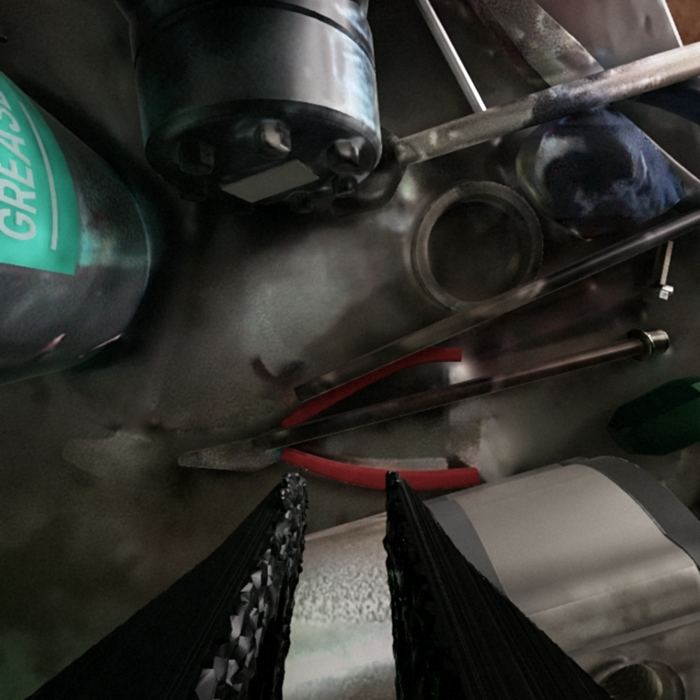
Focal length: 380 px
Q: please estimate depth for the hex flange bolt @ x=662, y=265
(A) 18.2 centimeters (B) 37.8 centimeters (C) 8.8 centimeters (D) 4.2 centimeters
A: A
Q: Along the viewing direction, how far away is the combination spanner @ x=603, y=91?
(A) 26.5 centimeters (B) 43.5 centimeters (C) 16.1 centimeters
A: C
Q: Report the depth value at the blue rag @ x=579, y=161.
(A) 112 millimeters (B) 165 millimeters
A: B
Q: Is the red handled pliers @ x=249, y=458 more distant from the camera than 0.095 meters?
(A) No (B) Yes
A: B
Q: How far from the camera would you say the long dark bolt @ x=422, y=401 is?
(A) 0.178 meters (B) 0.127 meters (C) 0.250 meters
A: A
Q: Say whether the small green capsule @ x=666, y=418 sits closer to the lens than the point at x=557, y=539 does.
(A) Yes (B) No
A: B
